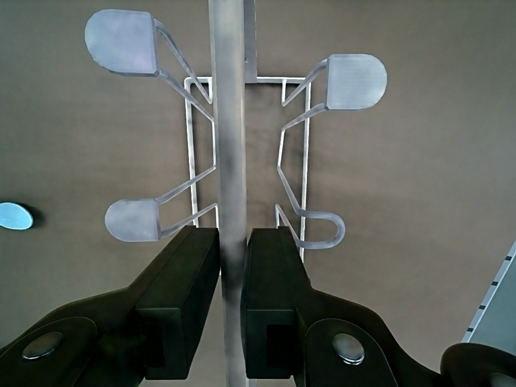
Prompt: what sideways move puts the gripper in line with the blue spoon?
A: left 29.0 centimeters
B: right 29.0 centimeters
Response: A

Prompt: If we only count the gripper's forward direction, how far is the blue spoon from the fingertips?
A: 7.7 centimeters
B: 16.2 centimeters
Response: B

